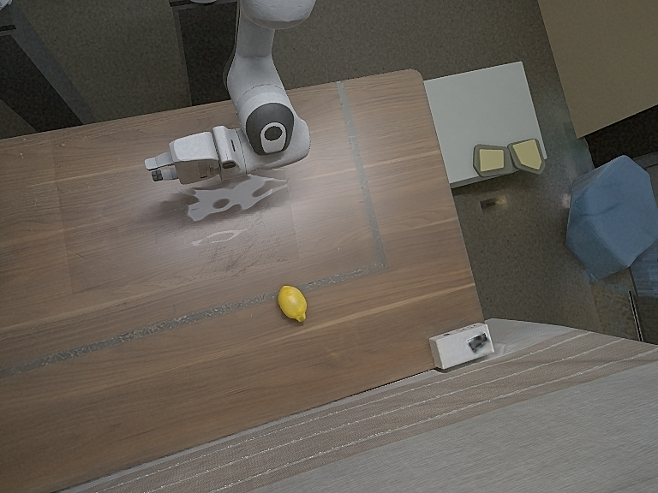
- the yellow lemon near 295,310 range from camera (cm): 115
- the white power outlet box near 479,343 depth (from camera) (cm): 124
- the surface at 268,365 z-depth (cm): 118
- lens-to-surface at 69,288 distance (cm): 111
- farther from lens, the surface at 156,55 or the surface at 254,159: surface at 156,55
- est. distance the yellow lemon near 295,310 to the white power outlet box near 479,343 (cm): 45
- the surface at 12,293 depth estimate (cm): 108
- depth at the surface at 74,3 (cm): 200
